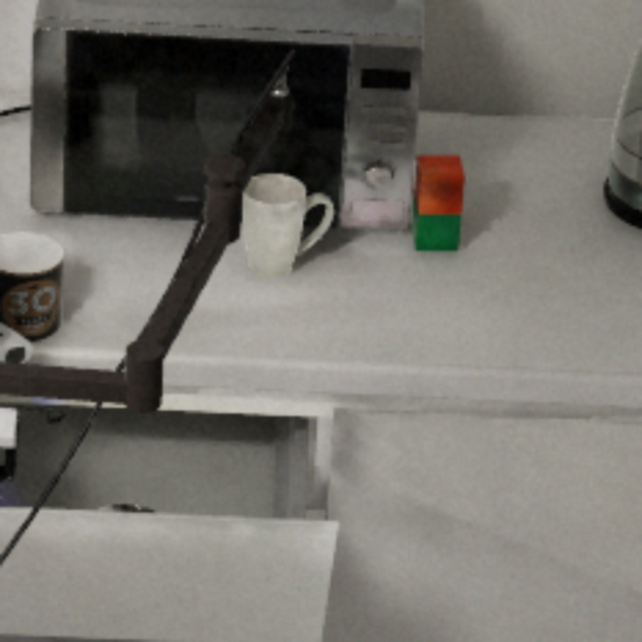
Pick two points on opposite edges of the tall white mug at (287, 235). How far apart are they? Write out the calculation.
Real span: about 10.9 cm
Endpoints: (287, 176), (287, 272)
Apparent span = 272 - 176 = 96 px
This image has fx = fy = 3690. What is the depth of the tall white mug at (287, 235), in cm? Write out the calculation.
Depth = focal length * real span / apparent span = 3690 * 10.9 / 96 = 419.0 cm
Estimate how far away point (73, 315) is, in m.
4.102
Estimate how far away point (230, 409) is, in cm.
409.8
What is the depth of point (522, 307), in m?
4.124
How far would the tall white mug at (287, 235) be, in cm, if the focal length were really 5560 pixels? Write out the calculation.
Depth = focal length * real span / apparent span = 5560 * 10.9 / 96 = 631.3 cm
